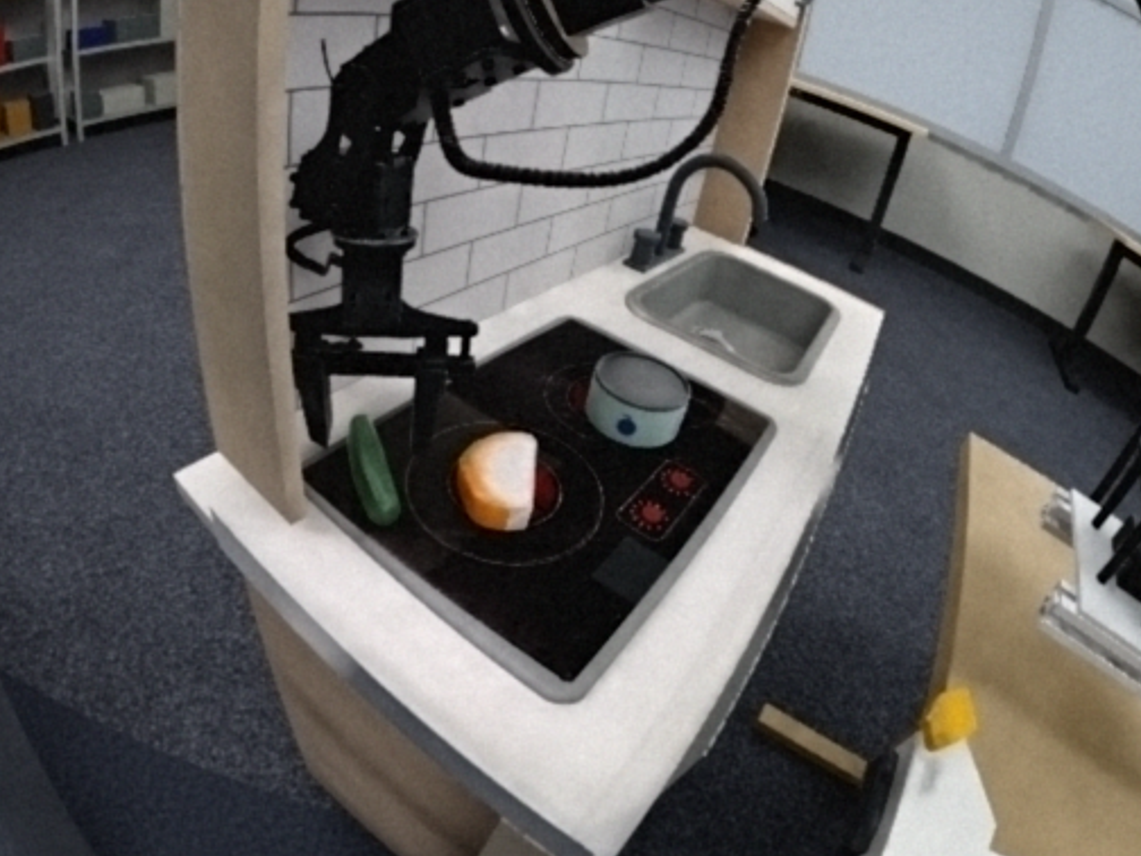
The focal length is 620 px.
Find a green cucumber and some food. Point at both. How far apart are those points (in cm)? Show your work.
Green cucumber: pixel (383, 499), depth ≈ 29.0 cm
Food: pixel (496, 497), depth ≈ 29.8 cm
Difference across the image ≈ 5.4 cm
Depth difference = 29.8 − 29.0 = 0.8 cm
Straight-line distance = √(difference across the image² + depth difference²) = √(5.4² + 0.8²) = 5.5 cm
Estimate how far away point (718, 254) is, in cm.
68.9
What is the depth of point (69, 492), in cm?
90.1
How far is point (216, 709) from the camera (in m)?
0.67
